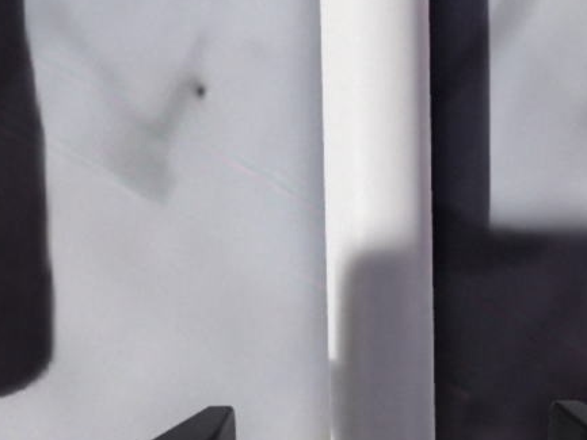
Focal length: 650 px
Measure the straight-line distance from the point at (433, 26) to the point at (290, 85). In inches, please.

~1.2 in

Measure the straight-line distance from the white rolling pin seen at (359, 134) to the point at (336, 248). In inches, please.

~0.8 in

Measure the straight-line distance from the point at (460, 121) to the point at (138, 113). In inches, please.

~2.6 in

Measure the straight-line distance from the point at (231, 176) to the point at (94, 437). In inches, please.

~2.4 in

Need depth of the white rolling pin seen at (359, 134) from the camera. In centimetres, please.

~11.2 cm

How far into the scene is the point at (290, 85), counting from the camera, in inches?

~5.2 in

